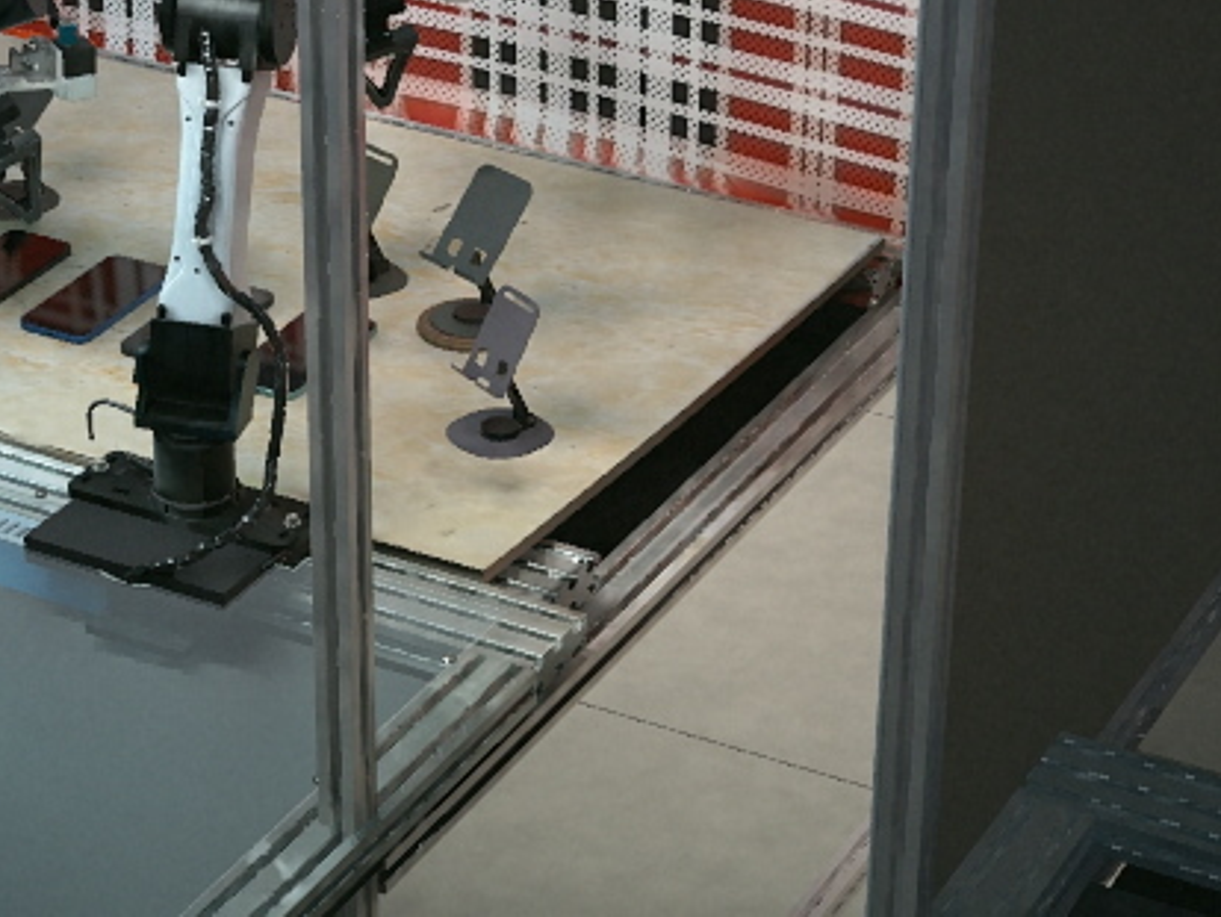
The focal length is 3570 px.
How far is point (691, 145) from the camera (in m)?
3.410
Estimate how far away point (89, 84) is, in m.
2.942
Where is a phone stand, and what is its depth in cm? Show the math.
Position in the image: (437, 322)
Edges: (431, 344), (496, 168)
Size in the image = sqrt((496 - 431)**2 + (344 - 168)**2) = 188 px
Actual size ~ 16.0 cm
Distance = focal length * actual size / size in the image = 3570 * 16.0 / 188 = 303.8 cm
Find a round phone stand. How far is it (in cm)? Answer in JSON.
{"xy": [508, 337], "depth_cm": 286.5}
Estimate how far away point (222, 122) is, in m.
2.676
